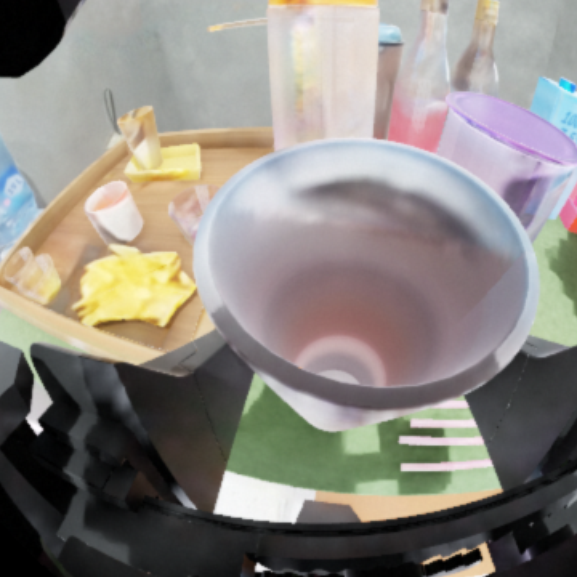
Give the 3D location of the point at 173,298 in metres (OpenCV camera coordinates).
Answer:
(-0.108, 0.012, 0.258)

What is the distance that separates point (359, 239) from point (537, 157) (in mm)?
168

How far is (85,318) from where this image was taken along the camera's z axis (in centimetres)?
25.1

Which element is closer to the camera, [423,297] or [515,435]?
[515,435]

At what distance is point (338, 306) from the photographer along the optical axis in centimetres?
14.8

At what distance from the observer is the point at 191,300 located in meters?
0.27

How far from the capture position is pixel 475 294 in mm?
73

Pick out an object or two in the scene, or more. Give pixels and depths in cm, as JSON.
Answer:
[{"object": "orange cap clear jug", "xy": [329, 95], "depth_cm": 21.3}, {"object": "yellow tub", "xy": [177, 162], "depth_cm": 43.0}, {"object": "tumbler", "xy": [314, 265], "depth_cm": 12.1}, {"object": "large water bottle", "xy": [8, 194], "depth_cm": 60.2}]

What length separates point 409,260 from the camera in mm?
105

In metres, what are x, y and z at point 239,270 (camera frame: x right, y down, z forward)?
(-0.014, -0.005, 0.081)

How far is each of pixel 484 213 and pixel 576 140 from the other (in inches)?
14.59

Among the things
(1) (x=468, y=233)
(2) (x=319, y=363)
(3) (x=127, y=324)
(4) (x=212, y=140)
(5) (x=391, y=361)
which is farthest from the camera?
(4) (x=212, y=140)

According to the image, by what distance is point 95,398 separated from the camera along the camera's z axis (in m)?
0.04

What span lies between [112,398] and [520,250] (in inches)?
3.54

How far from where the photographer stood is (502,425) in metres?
0.06

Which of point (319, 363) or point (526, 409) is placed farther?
point (319, 363)

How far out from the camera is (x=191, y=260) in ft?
1.00

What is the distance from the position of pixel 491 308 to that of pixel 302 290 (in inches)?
3.23
